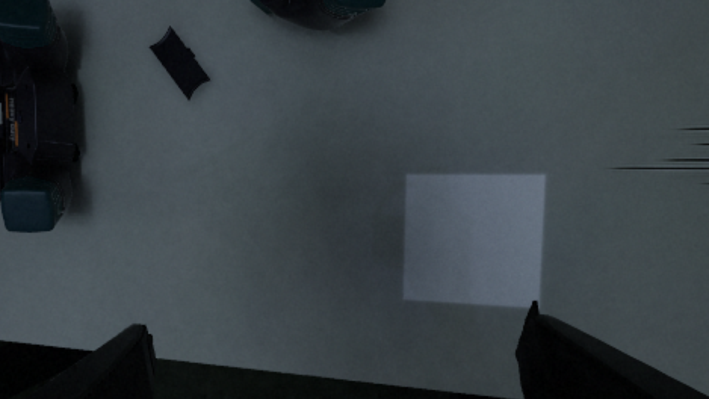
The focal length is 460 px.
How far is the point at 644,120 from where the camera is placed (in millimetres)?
291

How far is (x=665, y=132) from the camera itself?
28.9 centimetres

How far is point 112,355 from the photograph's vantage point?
0.229 feet

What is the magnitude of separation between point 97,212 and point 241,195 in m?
0.12

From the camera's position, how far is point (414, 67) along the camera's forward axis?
307mm

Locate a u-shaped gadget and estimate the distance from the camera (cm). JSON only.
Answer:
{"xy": [37, 74], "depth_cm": 30.4}

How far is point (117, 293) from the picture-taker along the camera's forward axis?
0.34 meters

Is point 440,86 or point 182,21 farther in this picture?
point 182,21

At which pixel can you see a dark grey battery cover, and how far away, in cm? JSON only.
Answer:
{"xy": [167, 52], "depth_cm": 32.8}

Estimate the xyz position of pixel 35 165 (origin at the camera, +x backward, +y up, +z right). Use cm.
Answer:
(-30.4, 2.4, -22.3)

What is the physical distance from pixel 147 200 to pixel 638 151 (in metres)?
0.32

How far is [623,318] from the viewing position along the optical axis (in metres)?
0.29

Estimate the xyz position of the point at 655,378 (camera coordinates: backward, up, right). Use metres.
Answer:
(-0.068, -0.025, 0.041)

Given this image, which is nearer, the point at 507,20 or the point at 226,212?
the point at 507,20

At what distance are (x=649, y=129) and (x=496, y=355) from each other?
0.16m

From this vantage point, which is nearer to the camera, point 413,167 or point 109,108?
point 413,167

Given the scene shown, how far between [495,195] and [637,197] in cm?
7.8

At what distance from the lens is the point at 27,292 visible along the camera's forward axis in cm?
35.1

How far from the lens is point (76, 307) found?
13.59 inches
